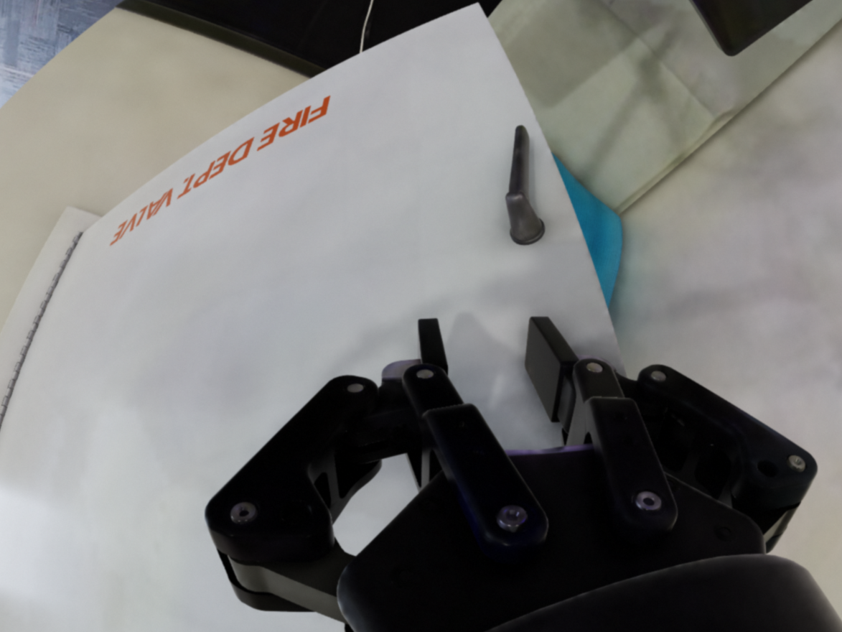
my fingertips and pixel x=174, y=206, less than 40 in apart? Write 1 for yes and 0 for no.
1
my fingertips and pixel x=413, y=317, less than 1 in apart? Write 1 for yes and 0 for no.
0
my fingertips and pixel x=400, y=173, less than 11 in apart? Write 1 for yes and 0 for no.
1
